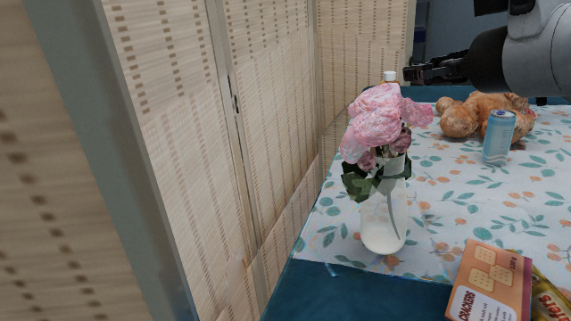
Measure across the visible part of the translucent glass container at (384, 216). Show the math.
Real span ~ 7.9 cm
Edges: (360, 216), (407, 216)
Span in pixels = 407 - 360 = 47 px
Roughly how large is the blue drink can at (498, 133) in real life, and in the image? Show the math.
Real span ~ 13.5 cm
Edges: (492, 164), (503, 109)
Span in pixels = sqrt((503 - 492)**2 + (164 - 109)**2) = 56 px
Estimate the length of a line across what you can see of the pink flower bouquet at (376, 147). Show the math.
Real span ~ 18.8 cm
Edges: (355, 201), (399, 91)
Span in pixels = sqrt((399 - 355)**2 + (201 - 91)**2) = 118 px
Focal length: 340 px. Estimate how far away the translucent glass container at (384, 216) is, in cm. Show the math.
Distance from the camera = focal length * real span / span in pixels = 340 * 7.9 / 47 = 57.1 cm
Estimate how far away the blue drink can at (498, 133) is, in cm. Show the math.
Distance from the camera = focal length * real span / span in pixels = 340 * 13.5 / 56 = 82.0 cm
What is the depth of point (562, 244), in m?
0.58
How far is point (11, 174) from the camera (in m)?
0.20
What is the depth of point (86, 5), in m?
0.15
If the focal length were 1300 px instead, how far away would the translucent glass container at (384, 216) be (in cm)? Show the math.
Distance from the camera = focal length * real span / span in pixels = 1300 * 7.9 / 47 = 218.5 cm
